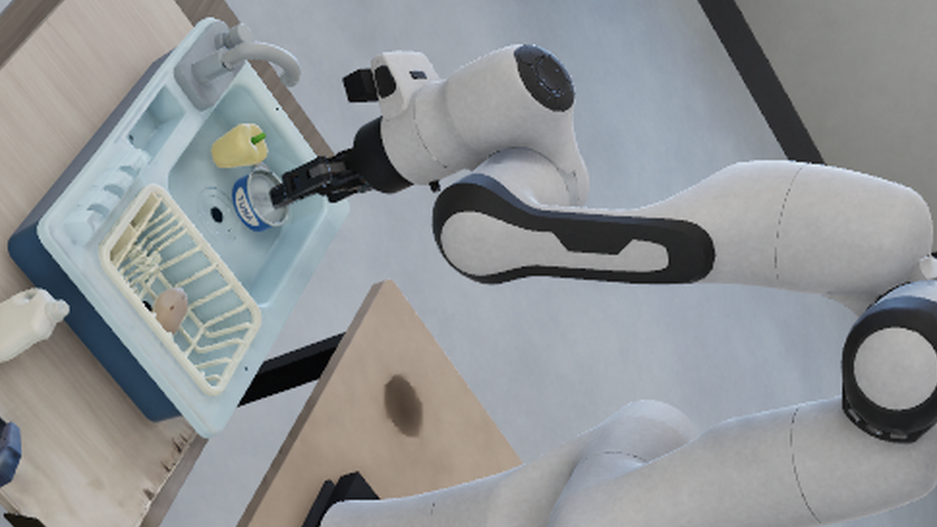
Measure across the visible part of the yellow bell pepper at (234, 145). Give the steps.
Actual span ≈ 5.7 cm
Endpoints: (210, 149), (264, 142)
Apparent span = √((264 − 210)² + (149 − 142)²) = 54 px
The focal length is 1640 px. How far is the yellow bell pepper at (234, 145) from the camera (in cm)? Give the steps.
Distance from the camera = focal length × actual span ÷ apparent span = 1640 × 5.7 ÷ 54 = 173.1 cm
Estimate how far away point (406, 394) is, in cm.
198.0
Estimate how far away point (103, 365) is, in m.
1.572
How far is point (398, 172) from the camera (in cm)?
159.0
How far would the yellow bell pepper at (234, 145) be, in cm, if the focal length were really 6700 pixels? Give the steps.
Distance from the camera = focal length × actual span ÷ apparent span = 6700 × 5.7 ÷ 54 = 707.2 cm
